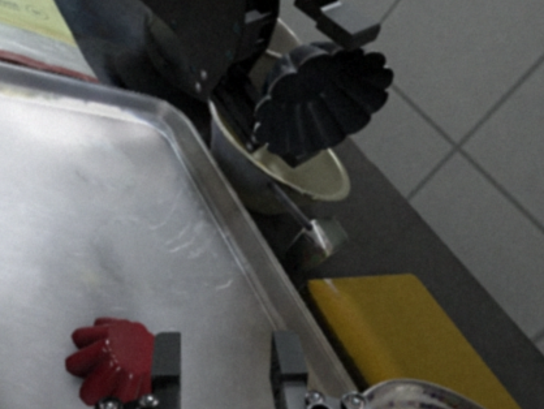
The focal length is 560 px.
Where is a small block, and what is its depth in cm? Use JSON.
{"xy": [312, 252], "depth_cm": 50.6}
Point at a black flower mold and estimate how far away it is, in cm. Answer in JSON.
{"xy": [357, 82], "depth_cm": 25.6}
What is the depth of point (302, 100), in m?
0.27
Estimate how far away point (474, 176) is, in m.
0.77
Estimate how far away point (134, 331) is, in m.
0.34
